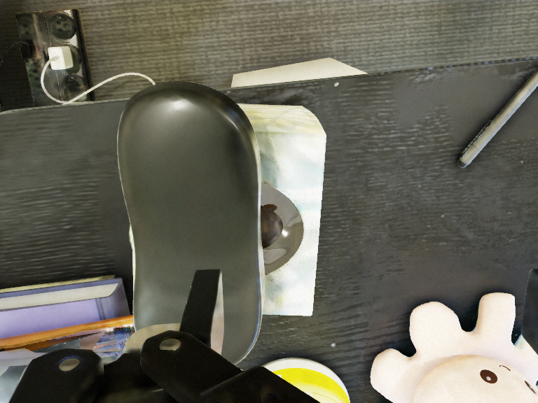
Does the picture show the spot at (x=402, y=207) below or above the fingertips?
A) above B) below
A)

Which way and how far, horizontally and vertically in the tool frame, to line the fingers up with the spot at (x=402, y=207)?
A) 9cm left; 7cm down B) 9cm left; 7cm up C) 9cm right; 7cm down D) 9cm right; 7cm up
C)

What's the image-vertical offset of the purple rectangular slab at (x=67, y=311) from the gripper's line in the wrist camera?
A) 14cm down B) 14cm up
A)

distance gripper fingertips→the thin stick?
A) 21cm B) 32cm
B)

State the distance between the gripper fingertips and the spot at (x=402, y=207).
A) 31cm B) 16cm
A)

